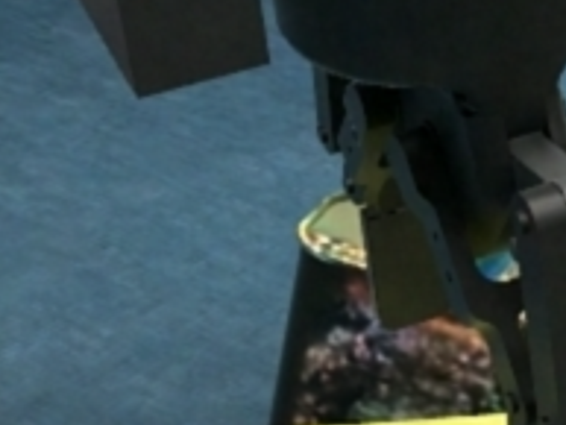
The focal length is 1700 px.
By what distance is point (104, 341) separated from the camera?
2.012 ft

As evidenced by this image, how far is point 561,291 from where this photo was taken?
0.33 m

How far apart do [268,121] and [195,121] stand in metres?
0.04

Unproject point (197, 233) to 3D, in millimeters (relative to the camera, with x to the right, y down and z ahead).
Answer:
(-34, 8, 696)

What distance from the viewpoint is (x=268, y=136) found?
0.79 m

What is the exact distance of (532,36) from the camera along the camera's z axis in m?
0.33

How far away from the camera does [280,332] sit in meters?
0.64

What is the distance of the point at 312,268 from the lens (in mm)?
515

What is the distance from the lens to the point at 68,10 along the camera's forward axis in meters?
0.89

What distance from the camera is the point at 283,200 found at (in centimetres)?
73.4

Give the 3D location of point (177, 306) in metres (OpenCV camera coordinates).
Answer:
(-0.039, 0.035, 0.642)

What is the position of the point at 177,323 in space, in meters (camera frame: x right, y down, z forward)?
(-0.039, 0.041, 0.631)

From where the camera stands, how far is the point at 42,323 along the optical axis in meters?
0.62
